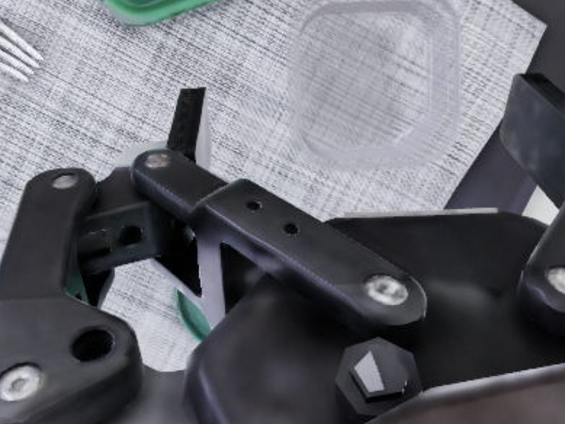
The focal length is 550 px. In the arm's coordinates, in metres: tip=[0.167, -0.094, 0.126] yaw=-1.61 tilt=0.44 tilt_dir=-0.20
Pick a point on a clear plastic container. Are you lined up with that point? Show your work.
Clear plastic container: at (355, 95)
Where the gripper would land: (290, 93)
Error right in the picture ≈ 0.042 m
Error up in the picture ≈ -0.002 m
Picture right, in the arm's axes = (cos(yaw), sin(yaw)) = (cos(-1.61), sin(-1.61)) = (-0.039, -0.999)
Picture up, in the arm's axes = (-sin(yaw), cos(yaw)) = (0.999, -0.039)
Move = error right · picture right + error up · picture up = 0.042 · (-0.039, -0.999) + (-0.002) · (0.999, -0.039) = (-0.004, -0.042) m
Target = tip + move = (0.167, -0.094) + (-0.004, -0.042) = (0.163, -0.136) m
Length of the move = √((-0.004)² + (-0.042)²) = 0.042 m
Lined up (within 0.02 m)? 0.042 ≥ 0.02, so no
